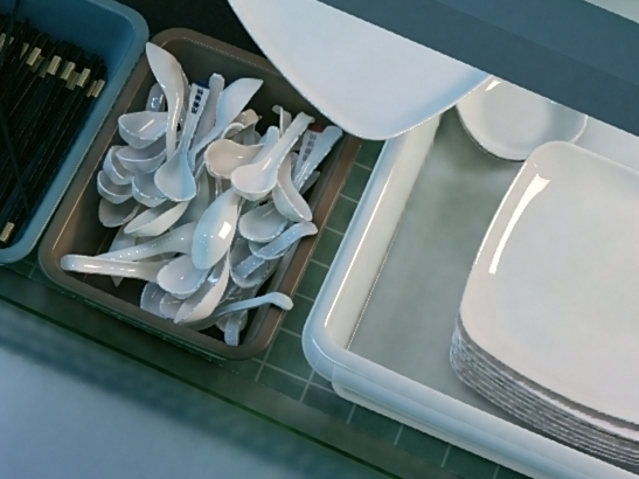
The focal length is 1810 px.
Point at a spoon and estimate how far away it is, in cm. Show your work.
Position in the image: (220, 216)
Edges: (199, 220), (233, 236)
Apparent size = sqrt((233 - 199)^2 + (236 - 220)^2) = 38 px
Physical size: about 3.5 cm
Distance = focal length * physical size / apparent size = 1810 * 3.5 / 38 = 166.7 cm
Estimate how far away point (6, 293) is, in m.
1.73
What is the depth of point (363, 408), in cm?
170.5
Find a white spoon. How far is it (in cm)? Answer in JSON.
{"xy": [159, 56], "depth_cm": 173.3}
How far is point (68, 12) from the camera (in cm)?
181.3
